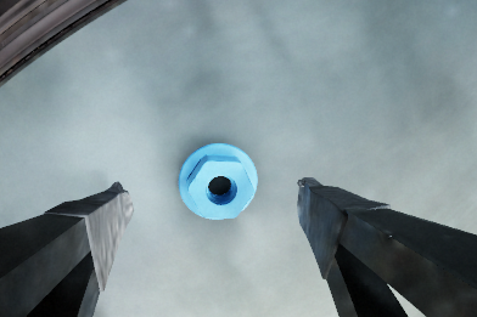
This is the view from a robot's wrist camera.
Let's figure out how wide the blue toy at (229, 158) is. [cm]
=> about 3.4 cm
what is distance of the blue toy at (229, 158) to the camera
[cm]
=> about 13.1 cm
